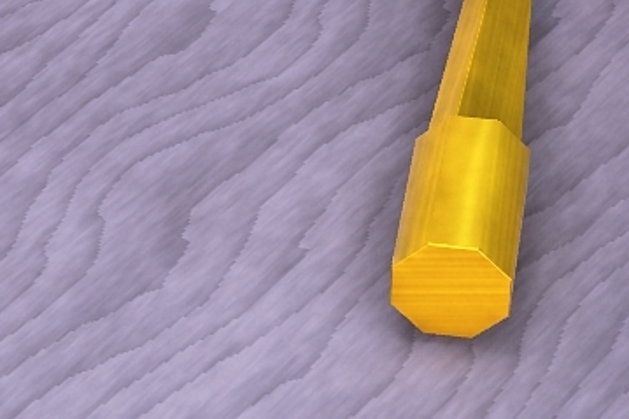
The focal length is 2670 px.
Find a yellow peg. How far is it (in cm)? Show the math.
Location: (473, 242)
Opposite edges: (412, 157), (528, 173)
Span in the image = √((528 - 412)² + (173 - 157)²) = 117 px
Physical span ≈ 1.6 cm
Distance from the camera = focal length · physical span / span in the image = 2670 · 1.6 / 117 = 36.5 cm
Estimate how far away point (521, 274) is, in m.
0.370
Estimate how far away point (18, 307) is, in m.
0.367
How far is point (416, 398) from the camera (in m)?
0.354
